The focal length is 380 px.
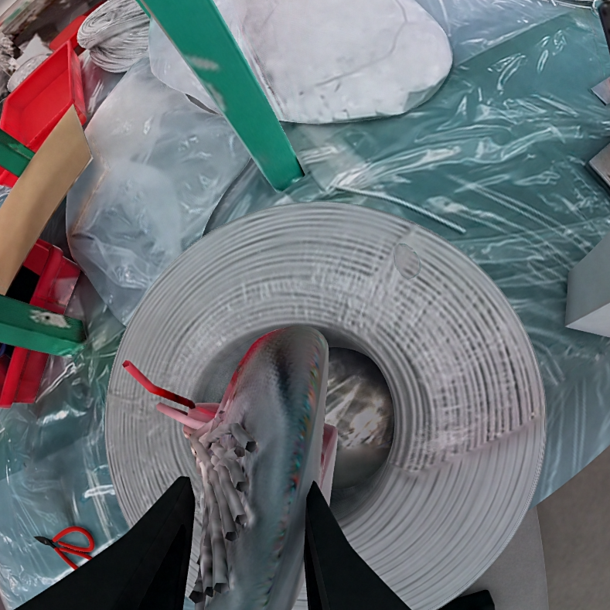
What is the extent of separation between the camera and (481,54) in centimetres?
40.1

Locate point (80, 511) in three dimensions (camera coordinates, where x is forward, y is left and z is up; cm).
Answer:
(38.6, 29.2, -28.1)

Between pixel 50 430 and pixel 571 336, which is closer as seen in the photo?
pixel 571 336

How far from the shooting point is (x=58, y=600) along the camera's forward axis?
0.04 metres

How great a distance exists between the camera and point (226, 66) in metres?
0.25

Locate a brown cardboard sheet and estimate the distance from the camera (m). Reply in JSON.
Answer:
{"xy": [42, 169], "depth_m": 0.433}

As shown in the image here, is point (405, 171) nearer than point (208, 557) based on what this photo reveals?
No

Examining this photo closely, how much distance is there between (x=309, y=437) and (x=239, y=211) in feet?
1.24

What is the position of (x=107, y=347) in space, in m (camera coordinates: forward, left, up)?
(0.433, 0.252, -0.057)

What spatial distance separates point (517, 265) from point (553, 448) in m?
0.18

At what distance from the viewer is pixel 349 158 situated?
1.345 feet

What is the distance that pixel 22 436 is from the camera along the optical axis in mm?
442

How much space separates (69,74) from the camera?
1.841 ft

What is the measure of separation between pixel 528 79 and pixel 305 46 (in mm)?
300

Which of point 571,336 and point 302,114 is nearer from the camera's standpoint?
point 571,336

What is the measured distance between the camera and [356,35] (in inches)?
15.30

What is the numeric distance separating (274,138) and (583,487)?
1.20m

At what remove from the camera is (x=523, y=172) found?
13.82 inches
